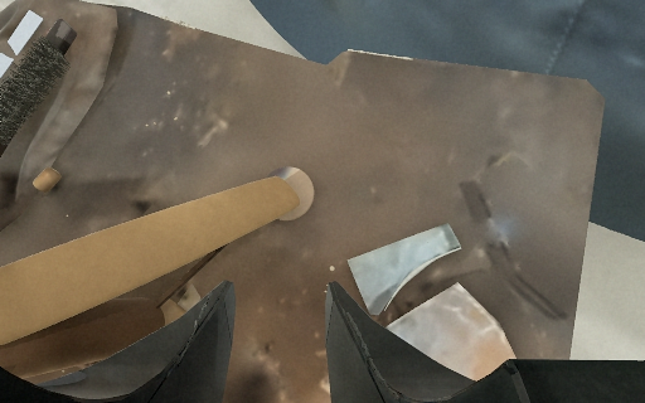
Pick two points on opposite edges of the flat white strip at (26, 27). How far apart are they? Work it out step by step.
Real size: about 3.4 cm
Edges: (12, 48), (36, 14)
Size in the image = sqrt((36 - 12)^2 + (48 - 14)^2) = 42 px
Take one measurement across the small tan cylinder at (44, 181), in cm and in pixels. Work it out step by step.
Real size: about 2.0 cm
Edges: (38, 188), (56, 170)
Size in the image = sqrt((56 - 38)^2 + (188 - 170)^2) = 25 px
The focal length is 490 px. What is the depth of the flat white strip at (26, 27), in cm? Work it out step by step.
Distance from the camera = focal length * real size / size in the image = 490 * 3.4 / 42 = 39.7 cm
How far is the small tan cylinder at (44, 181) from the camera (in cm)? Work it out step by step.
Distance from the camera = focal length * real size / size in the image = 490 * 2.0 / 25 = 39.2 cm
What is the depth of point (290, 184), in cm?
37.5
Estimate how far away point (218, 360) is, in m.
0.120
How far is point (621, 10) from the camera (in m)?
0.399
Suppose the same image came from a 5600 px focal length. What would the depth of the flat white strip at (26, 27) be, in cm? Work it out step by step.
Distance from the camera = focal length * real size / size in the image = 5600 * 3.4 / 42 = 453.3 cm
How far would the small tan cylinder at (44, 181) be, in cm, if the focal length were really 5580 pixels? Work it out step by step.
Distance from the camera = focal length * real size / size in the image = 5580 * 2.0 / 25 = 446.4 cm
